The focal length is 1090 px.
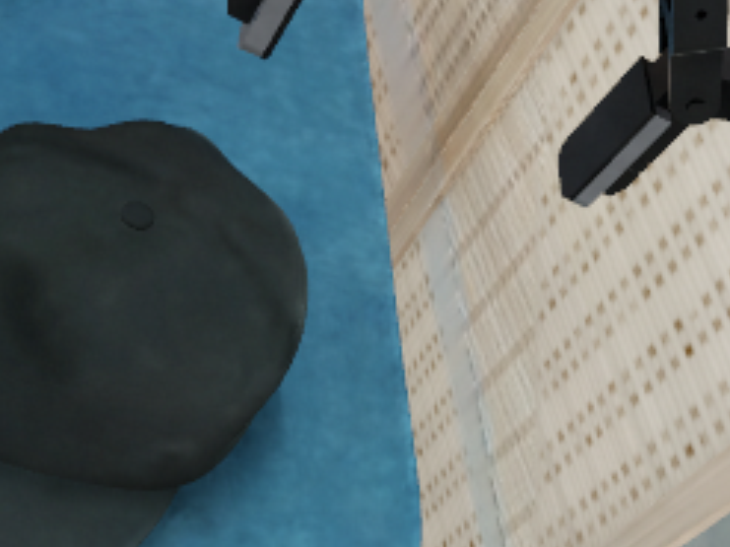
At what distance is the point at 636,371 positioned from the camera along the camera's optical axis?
80.7 cm

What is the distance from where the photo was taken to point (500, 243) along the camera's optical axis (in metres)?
0.99

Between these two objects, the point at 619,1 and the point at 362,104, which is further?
the point at 619,1

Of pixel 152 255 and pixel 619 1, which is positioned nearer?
pixel 152 255

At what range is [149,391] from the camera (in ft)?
1.55

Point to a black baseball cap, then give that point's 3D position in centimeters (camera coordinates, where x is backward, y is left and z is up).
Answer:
(152, 270), at (-48.1, 8.9, 0.0)

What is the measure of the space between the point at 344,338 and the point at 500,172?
0.42m

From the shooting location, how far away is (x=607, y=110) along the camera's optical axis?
0.931ft

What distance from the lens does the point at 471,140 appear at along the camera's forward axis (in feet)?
3.39

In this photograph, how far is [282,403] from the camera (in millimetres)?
580

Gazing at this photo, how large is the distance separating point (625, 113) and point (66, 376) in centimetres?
27.1

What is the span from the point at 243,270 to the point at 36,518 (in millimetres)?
139

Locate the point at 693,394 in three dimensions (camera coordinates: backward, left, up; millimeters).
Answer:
(-749, -234, -86)

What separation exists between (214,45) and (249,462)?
29.7 centimetres

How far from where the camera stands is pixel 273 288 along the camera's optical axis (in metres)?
0.52

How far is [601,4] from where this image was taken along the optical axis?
87.8 centimetres

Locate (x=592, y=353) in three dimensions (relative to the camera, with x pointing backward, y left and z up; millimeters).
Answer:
(-857, -183, -64)

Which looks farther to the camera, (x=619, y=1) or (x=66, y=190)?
(x=619, y=1)
